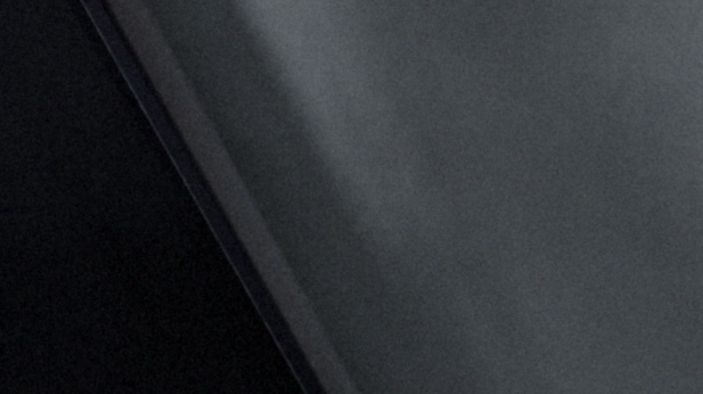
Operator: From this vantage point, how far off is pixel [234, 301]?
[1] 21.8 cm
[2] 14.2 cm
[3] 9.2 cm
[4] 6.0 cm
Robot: 2
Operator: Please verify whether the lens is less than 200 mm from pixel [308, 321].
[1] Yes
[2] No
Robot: 1
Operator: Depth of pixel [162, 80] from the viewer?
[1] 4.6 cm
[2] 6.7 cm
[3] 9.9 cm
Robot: 3
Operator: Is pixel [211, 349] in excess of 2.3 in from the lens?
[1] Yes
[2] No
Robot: 1
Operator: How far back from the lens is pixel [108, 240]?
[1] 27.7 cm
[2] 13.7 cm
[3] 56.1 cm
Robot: 2
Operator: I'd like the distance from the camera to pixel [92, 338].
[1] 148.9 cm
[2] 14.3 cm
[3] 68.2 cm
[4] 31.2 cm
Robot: 2
